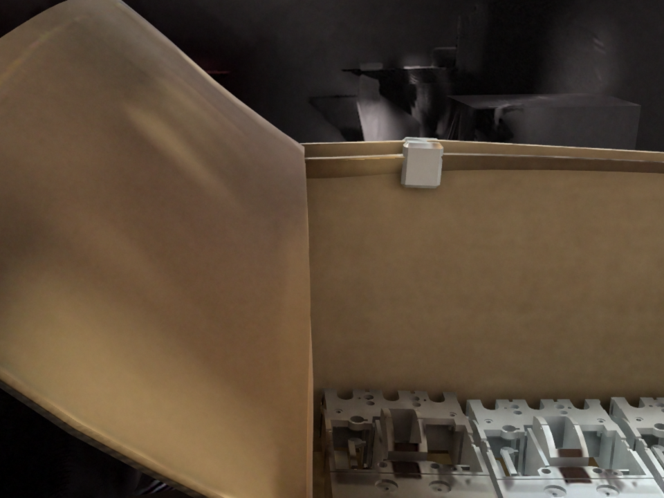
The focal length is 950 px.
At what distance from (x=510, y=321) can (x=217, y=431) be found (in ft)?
1.082

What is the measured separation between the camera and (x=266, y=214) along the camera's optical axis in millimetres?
326

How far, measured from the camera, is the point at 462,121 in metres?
1.302

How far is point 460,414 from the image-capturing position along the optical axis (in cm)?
49.6

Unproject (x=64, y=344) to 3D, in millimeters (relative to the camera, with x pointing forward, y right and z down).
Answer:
(188, -53, 19)

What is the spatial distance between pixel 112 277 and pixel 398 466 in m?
0.256

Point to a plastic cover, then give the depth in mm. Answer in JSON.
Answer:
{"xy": [395, 460], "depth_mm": 449}

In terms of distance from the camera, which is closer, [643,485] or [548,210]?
[643,485]

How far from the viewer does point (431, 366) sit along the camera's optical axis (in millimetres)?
516

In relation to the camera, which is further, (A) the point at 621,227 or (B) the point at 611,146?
(B) the point at 611,146

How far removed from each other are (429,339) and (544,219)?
3.49 inches

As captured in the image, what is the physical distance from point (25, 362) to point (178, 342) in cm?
4.7

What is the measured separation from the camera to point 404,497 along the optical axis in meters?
0.421

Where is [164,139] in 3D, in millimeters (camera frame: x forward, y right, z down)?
(308, -54, -36)

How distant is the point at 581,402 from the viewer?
0.527 m

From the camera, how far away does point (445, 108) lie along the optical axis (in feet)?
4.435

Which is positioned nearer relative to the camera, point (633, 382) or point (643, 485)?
point (643, 485)

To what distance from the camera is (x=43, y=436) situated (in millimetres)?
1087
